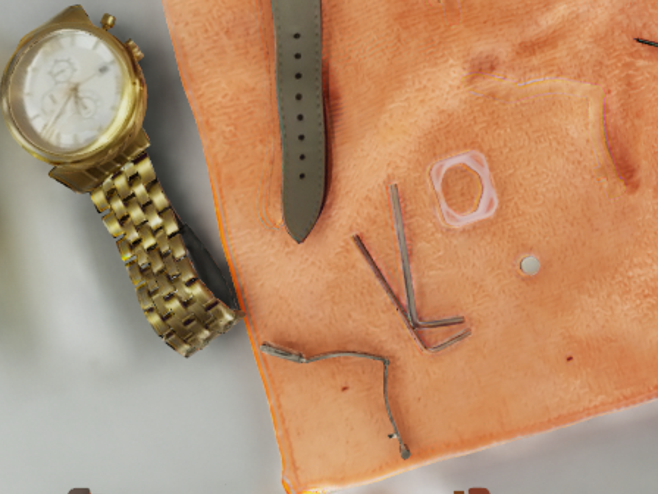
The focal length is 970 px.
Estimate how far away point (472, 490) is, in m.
0.19
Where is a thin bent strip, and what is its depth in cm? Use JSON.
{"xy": [265, 346], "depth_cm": 32.7}
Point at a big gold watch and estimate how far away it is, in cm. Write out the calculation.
Pixel: (102, 138)
Edges: (30, 31), (240, 318)
Span in the image = sqrt((240 - 30)^2 + (318 - 31)^2) = 356 px
Real span: about 11.5 cm
Distance from the camera = focal length * real span / span in the image = 970 * 11.5 / 356 = 31.3 cm
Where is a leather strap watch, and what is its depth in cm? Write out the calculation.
Pixel: (300, 125)
Edges: (279, 122), (328, 119)
Span in the image = sqrt((328 - 279)^2 + (122 - 119)^2) = 49 px
Real span: about 1.7 cm
Distance from the camera = focal length * real span / span in the image = 970 * 1.7 / 49 = 33.7 cm
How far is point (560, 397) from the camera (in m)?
0.34
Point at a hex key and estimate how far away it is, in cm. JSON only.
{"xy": [398, 230], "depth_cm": 32.8}
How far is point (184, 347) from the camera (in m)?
0.32
